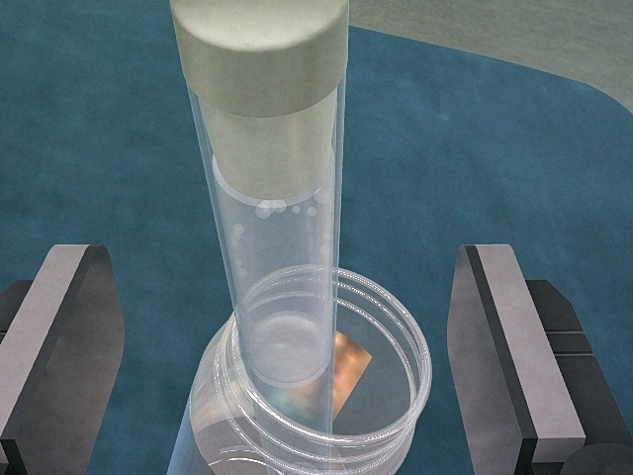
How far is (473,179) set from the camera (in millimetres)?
415

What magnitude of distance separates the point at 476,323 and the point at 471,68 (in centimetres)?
42.5

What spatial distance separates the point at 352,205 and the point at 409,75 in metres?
0.135

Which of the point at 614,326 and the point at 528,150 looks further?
the point at 528,150

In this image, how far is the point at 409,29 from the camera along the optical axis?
1999 mm

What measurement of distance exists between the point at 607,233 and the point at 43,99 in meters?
0.315

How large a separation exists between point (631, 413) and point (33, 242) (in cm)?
27.7

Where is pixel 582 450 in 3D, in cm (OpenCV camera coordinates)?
(2.7, 2.1, 7.3)

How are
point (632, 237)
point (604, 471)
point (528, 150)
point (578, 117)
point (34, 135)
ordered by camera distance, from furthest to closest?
point (578, 117)
point (528, 150)
point (632, 237)
point (34, 135)
point (604, 471)

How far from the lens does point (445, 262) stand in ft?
1.196

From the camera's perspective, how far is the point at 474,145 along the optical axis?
0.436 meters

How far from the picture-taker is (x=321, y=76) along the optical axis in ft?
0.274

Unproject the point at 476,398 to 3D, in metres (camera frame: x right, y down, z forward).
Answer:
(0.021, 0.021, 0.097)

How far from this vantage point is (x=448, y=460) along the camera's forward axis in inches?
11.47

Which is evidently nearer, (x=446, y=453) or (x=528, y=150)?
(x=446, y=453)

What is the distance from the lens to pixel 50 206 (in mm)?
321

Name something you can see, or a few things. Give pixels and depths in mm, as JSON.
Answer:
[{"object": "clear tube", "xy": [293, 201], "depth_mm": 99}]

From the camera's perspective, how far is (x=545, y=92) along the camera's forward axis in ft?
1.639
